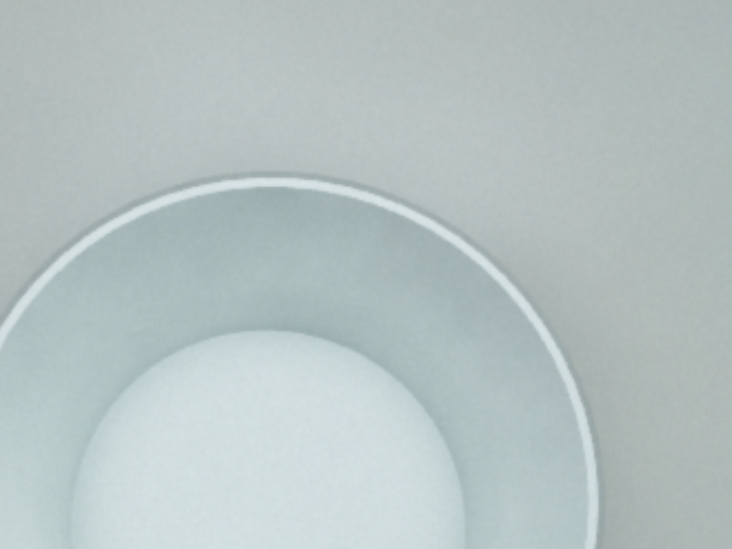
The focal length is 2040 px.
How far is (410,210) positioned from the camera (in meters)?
0.392

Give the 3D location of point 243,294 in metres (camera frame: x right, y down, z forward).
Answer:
(-0.026, 0.004, 0.428)

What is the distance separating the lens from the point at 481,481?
42.7cm

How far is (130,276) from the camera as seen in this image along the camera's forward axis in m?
0.404

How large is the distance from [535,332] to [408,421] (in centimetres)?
5.6

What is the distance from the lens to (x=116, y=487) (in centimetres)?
42.7

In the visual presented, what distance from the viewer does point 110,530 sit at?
0.425 metres

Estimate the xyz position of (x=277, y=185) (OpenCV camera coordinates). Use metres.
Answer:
(-0.017, -0.017, 0.391)

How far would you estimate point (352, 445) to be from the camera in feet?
1.423

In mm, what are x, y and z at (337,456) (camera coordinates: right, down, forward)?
(-6, 39, 433)

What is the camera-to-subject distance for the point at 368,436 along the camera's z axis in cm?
43.5

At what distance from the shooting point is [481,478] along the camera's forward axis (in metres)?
0.427

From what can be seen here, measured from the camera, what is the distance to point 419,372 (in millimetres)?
432
